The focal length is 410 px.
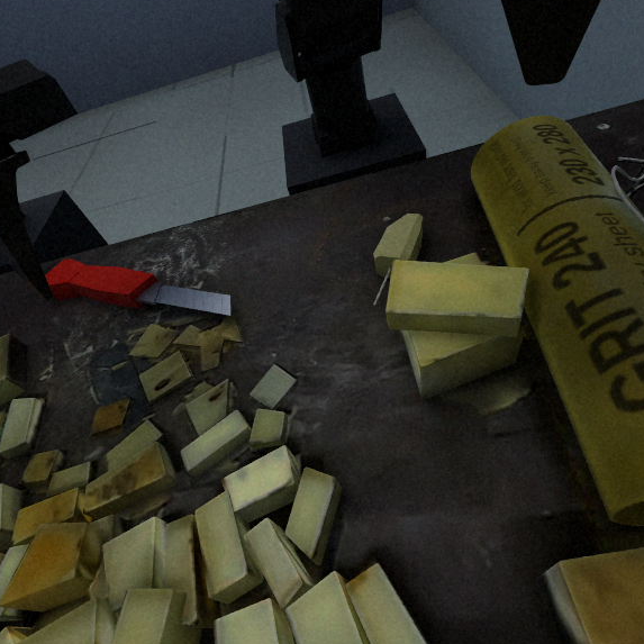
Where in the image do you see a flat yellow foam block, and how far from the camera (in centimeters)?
[499, 304], 20.0 centimeters

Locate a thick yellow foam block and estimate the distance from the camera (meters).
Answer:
(472, 356), 0.214 meters

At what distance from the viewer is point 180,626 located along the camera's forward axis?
0.559 feet

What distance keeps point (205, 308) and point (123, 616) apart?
0.629ft

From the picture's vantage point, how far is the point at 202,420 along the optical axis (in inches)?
9.95

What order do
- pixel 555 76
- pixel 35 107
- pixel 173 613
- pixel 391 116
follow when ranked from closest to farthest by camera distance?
pixel 555 76
pixel 173 613
pixel 35 107
pixel 391 116

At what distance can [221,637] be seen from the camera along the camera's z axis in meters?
0.163

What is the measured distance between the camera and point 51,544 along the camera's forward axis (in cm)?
19.9

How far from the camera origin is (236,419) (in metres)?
0.240

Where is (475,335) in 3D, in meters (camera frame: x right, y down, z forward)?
(0.078, 0.007, 0.209)

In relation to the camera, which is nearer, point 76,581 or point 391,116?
point 76,581

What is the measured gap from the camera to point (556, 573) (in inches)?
5.51

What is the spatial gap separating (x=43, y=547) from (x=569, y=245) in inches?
11.77

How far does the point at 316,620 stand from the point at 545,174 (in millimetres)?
250

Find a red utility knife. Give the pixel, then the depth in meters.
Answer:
[97, 283], 0.344 meters

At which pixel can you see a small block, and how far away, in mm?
(74,555), 193 mm

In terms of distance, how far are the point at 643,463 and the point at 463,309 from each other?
91mm

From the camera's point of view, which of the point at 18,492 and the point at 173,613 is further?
the point at 18,492

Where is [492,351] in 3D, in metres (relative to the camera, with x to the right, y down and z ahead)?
(0.090, 0.016, 0.216)

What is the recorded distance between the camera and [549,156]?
9.54 inches

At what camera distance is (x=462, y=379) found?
0.751 ft
